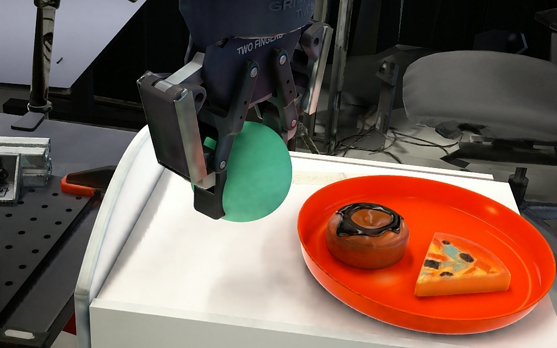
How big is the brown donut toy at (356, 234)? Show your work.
Physical span ~ 5.9 cm
Edges: (325, 230), (408, 242)
Span in the image = sqrt((408 - 325)**2 + (242 - 230)**2) = 84 px
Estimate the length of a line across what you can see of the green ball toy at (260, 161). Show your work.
Physical span ~ 6.0 cm
Edges: (252, 221), (265, 125)
Span in the image = sqrt((265 - 252)**2 + (221 - 125)**2) = 97 px
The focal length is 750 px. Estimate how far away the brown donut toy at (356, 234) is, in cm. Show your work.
Distance from the camera = focal length * physical span / span in the image = 750 * 5.9 / 84 = 52.7 cm
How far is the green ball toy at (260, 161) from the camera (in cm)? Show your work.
Distance from the camera = focal length * physical span / span in the image = 750 * 6.0 / 97 = 46.4 cm
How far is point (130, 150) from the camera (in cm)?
54.2
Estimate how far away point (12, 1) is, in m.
1.438
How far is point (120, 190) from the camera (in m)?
0.508
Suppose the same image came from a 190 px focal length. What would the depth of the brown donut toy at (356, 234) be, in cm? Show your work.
Distance from the camera = focal length * physical span / span in the image = 190 * 5.9 / 84 = 13.3 cm
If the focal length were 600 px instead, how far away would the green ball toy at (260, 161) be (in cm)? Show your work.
Distance from the camera = focal length * physical span / span in the image = 600 * 6.0 / 97 = 37.1 cm
